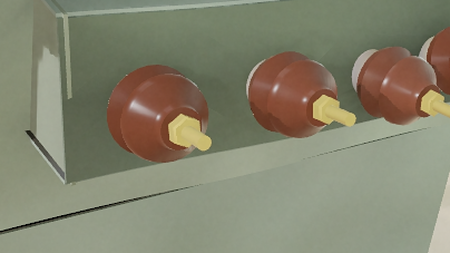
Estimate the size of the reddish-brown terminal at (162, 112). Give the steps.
True size ≈ 7.0 cm
Edge pixels: (107, 118), (208, 108)
Size in the image = √((208 − 107)² + (118 − 108)²) = 101 px
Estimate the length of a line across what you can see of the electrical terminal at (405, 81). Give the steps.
True size ≈ 6.9 cm
Edge pixels: (402, 48), (409, 124)
Size in the image = √((409 − 402)² + (124 − 48)²) = 76 px
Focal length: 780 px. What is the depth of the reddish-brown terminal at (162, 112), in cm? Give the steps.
Depth = focal length × true size / size in the image = 780 × 7.0 / 101 = 54.1 cm
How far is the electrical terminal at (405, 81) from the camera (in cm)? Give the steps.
Depth = focal length × true size / size in the image = 780 × 6.9 / 76 = 70.8 cm
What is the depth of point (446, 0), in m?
0.768
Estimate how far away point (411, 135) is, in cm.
93.8
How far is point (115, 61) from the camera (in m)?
0.565
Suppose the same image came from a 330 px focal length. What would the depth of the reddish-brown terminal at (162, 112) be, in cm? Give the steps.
Depth = focal length × true size / size in the image = 330 × 7.0 / 101 = 22.9 cm
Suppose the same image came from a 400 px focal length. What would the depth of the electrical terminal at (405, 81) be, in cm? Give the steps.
Depth = focal length × true size / size in the image = 400 × 6.9 / 76 = 36.3 cm
